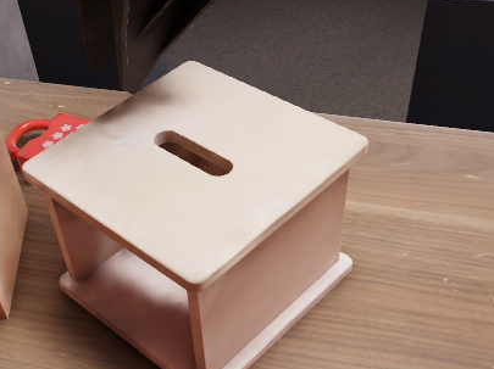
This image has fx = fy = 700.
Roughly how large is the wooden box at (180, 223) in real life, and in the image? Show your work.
Actual span ≈ 19.3 cm
Edge pixels: (88, 310), (302, 108)
Span in pixels = √((302 - 88)² + (310 - 108)²) = 294 px
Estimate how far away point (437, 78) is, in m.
0.802
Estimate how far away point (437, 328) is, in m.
0.449
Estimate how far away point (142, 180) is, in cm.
40.0
